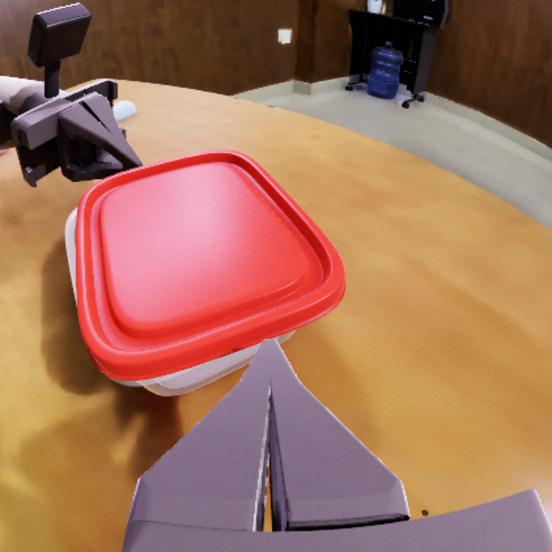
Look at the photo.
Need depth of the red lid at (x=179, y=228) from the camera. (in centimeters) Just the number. 16.2
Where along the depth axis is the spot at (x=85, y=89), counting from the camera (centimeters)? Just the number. 22.2
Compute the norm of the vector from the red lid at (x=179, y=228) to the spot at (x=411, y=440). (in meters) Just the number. 0.157
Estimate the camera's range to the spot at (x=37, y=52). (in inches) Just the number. 6.3
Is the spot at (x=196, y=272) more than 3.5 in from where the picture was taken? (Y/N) Y
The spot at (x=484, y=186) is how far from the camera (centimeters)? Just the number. 129.3
